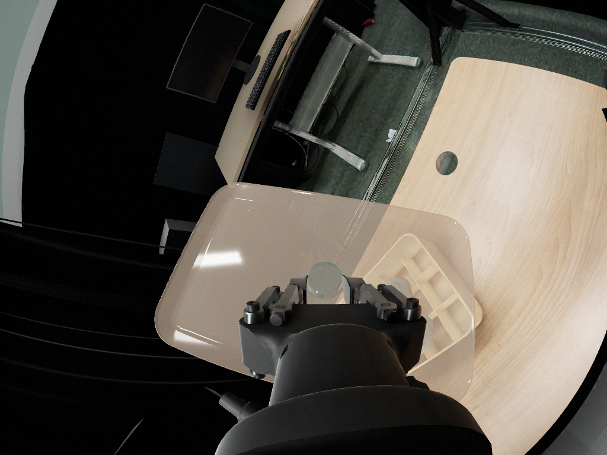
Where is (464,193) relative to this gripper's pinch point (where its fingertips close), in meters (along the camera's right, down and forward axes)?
(0.265, -0.107, 0.167)

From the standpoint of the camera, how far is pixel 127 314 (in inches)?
49.10

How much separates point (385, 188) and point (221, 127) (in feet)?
4.098

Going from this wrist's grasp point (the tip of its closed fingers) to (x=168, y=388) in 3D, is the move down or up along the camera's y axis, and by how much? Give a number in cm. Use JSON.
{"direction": "down", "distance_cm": 76.4}

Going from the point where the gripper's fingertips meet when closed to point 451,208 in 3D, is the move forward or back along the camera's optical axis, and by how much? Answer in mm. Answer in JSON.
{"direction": "forward", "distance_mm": 187}

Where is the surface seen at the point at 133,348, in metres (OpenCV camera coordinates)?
(-0.945, 0.669, 1.131)

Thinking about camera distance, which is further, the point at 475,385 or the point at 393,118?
the point at 393,118

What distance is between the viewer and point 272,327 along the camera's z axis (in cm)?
11.3

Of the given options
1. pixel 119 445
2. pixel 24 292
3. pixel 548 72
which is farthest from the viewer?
pixel 24 292

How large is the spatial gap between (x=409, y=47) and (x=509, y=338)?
1.722 metres

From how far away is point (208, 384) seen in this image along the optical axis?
3.794 ft

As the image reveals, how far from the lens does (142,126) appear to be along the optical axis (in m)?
1.538

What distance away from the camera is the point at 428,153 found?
1.554ft

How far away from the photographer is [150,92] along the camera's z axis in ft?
4.702

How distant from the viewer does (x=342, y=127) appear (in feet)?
5.788

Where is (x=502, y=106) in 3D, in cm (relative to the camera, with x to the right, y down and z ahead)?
(35.7, -21.6, 33.9)

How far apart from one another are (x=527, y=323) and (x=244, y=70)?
163.7 cm

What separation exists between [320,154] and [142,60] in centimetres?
151.8

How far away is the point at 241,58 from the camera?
5.315 ft

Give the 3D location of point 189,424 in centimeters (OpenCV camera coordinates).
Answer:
(-54.0, 93.3, 91.1)

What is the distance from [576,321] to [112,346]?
1742mm

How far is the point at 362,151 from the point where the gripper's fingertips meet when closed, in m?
1.467

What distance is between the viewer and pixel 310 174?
2006 millimetres

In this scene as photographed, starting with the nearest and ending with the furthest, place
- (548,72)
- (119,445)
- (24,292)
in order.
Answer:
1. (548,72)
2. (119,445)
3. (24,292)

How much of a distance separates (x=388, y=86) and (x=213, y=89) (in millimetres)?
1071

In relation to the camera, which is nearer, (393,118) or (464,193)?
(464,193)

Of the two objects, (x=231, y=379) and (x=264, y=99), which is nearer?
(x=264, y=99)
